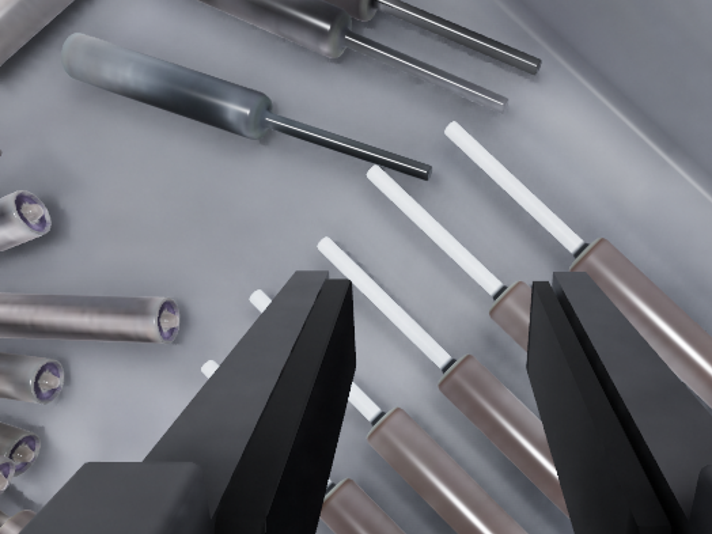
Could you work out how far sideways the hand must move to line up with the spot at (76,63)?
3.2 inches to the left.

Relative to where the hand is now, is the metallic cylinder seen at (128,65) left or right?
Left.

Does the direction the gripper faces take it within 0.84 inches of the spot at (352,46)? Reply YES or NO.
NO.

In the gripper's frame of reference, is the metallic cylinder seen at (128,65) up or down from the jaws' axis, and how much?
1.1 inches up.

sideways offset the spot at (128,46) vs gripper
2.9 inches to the left.

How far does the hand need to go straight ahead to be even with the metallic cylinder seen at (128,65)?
Around 3.1 inches.

